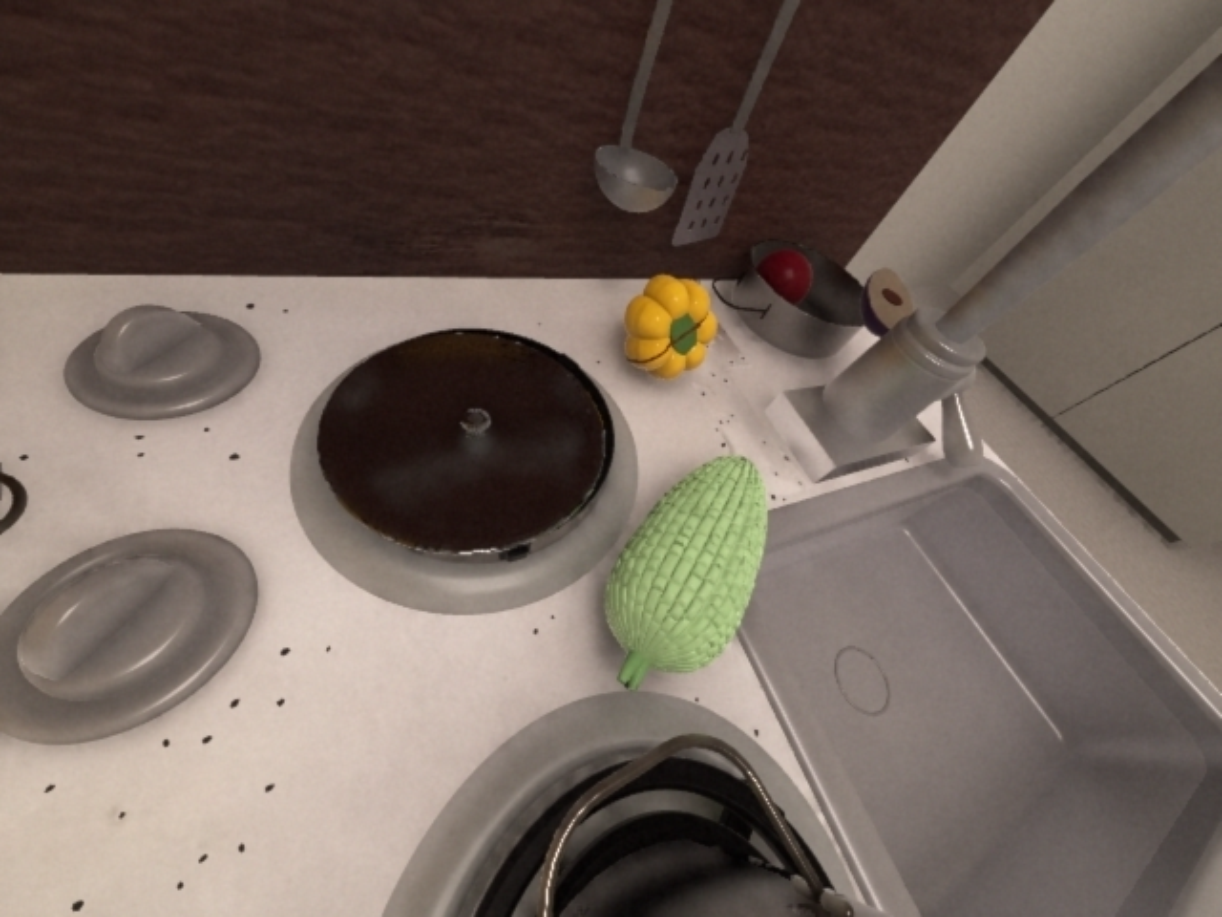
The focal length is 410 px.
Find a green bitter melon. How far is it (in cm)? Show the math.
Location: (680, 591)
Opposite edges: (628, 539), (746, 606)
Span in pixels = sqrt((746 - 628)^2 + (606 - 539)^2) = 136 px
True span: about 4.0 cm
Depth = focal length * true span / span in pixels = 410 * 4.0 / 136 = 12.1 cm
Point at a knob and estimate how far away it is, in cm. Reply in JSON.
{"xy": [128, 604], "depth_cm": 10.1}
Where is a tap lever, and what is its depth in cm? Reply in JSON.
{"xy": [957, 455], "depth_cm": 21.7}
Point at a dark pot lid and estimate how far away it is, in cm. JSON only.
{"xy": [421, 461], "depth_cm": 13.2}
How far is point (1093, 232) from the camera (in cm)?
13.2
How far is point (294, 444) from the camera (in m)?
0.142
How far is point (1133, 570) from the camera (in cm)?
104.8
